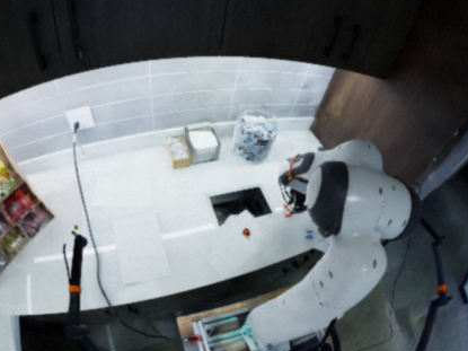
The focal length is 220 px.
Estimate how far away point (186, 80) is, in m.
0.904
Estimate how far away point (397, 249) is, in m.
1.948
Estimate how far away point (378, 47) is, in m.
0.627
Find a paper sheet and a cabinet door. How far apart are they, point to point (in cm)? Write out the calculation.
Paper sheet: at (232, 235), depth ≈ 90.3 cm
Cabinet door: at (370, 42), depth ≈ 60.0 cm
Offset across the image ≈ 91.4 cm
Depth offset = 90.3 − 60.0 = 30.3 cm
Total distance = √(offset across the image² + depth offset²) = √(91.4² + 30.3²) = 96.3 cm
